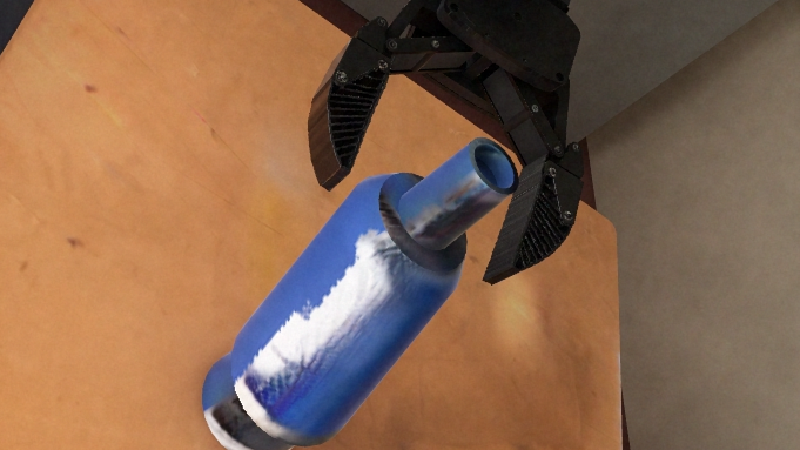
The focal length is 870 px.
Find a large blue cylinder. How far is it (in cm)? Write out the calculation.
Position in the image: (360, 290)
Endpoints: (304, 249), (414, 338)
Size in the image = √((414 - 304)² + (338 - 249)²) = 141 px
Physical size ≈ 6.8 cm
Distance from the camera = focal length × physical size / size in the image = 870 × 6.8 / 141 = 42.0 cm
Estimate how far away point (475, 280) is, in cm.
70.0
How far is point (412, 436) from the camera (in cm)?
58.3
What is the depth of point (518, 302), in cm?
71.9
